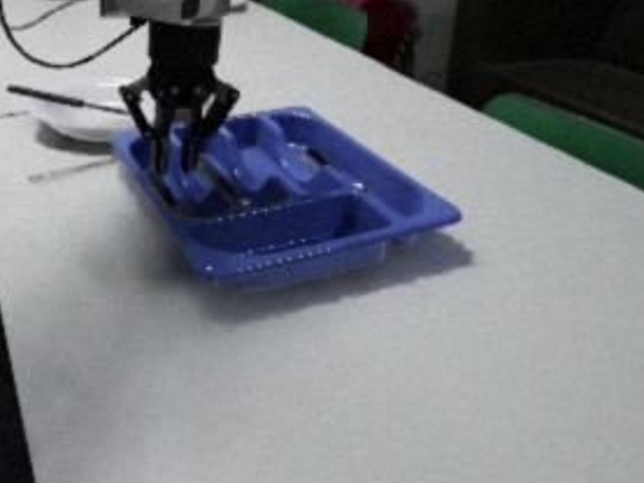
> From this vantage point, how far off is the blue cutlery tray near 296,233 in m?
About 0.732 m
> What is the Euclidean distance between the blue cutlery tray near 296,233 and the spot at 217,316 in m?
About 0.147 m
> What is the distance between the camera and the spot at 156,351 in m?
About 0.577 m
